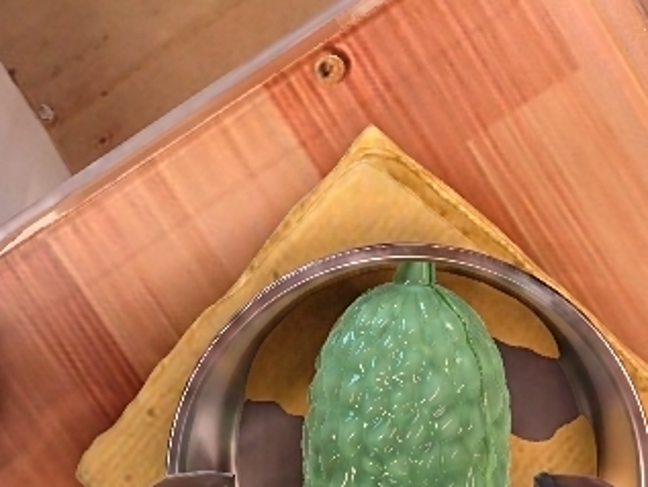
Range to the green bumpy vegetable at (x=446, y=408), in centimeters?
About 21.1cm
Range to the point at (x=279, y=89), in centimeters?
About 25.3cm
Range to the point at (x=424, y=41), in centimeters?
About 25.0cm
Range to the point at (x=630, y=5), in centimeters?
About 24.6cm
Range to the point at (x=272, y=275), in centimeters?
About 24.9cm
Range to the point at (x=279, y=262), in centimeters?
About 24.9cm
